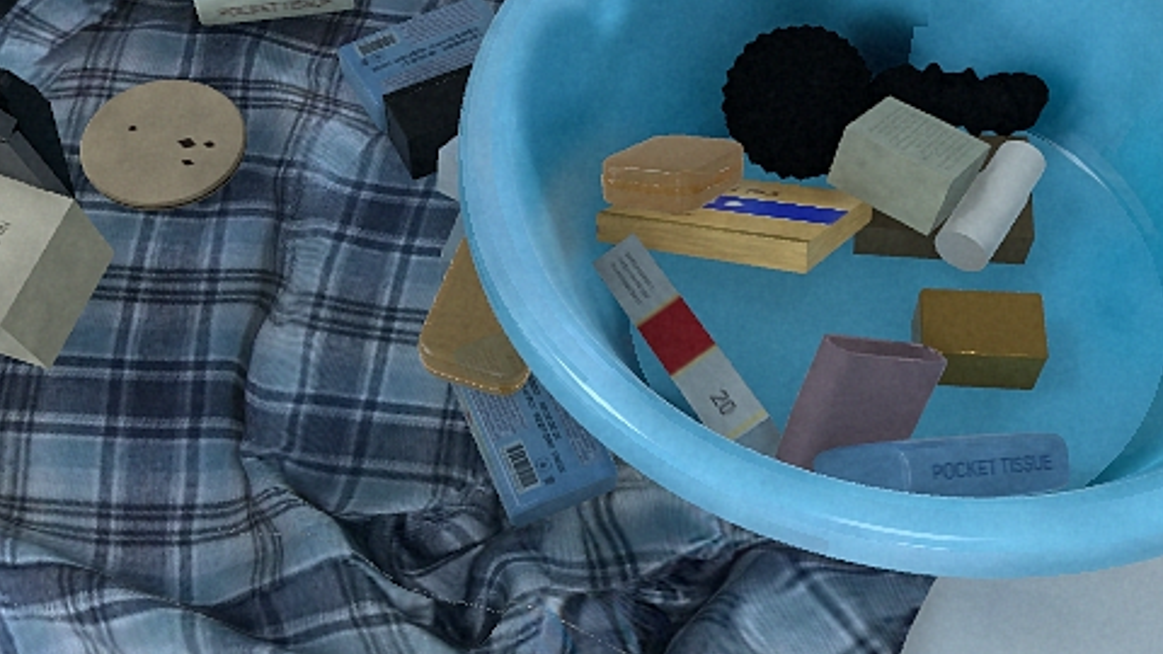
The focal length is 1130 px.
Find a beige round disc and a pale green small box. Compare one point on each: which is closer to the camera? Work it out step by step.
Beige round disc: pixel (161, 161), depth: about 49.1 cm
Pale green small box: pixel (890, 151), depth: about 43.1 cm
Compare the depths: 43.1 < 49.1
Closer to the camera: pale green small box
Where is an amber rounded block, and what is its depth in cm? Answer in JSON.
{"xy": [713, 173], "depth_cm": 43.9}
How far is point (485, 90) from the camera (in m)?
0.384
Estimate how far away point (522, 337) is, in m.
0.335
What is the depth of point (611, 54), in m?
0.443
